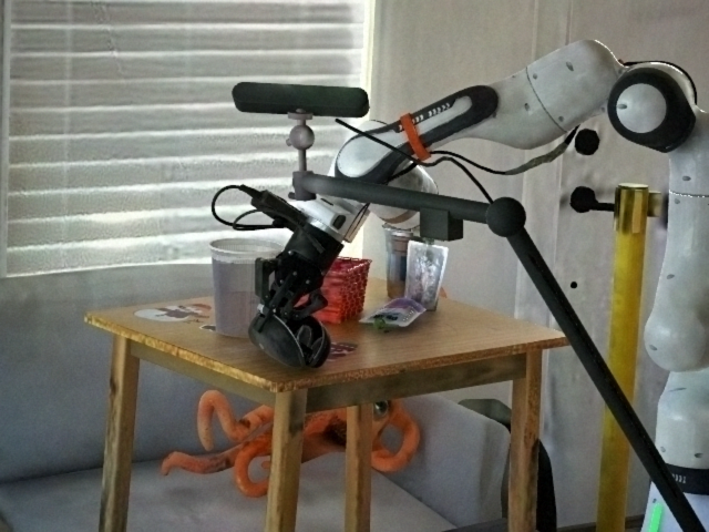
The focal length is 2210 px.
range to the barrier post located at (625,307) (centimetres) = 481
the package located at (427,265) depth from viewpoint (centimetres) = 367
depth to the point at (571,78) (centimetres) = 308
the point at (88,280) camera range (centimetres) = 449
